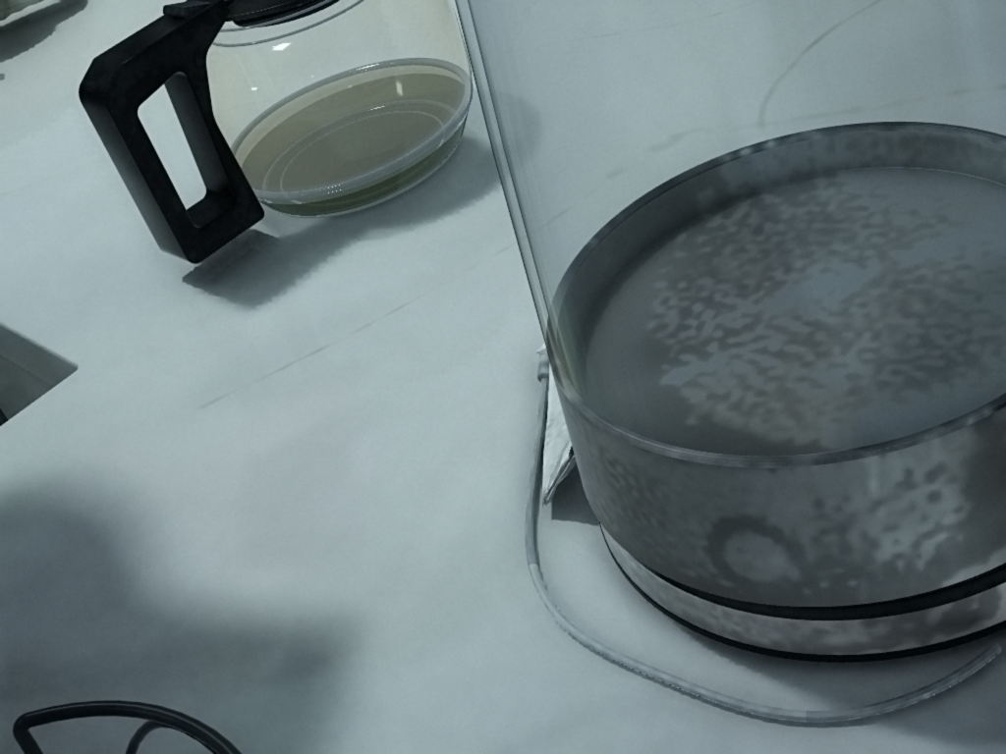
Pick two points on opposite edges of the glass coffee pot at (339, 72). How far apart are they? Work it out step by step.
True span: about 16.1 cm
Edge pixels: (110, 157), (463, 41)
Span in pixels = sqrt((463 - 110)^2 + (157 - 41)^2) = 372 px
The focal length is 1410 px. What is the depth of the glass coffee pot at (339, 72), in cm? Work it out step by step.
Distance from the camera = focal length * true span / span in pixels = 1410 * 16.1 / 372 = 61.0 cm
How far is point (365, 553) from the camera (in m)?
0.451
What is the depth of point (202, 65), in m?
0.589
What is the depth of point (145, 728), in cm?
31.2
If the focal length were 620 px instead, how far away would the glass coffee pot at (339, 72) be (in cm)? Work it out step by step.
Distance from the camera = focal length * true span / span in pixels = 620 * 16.1 / 372 = 26.8 cm
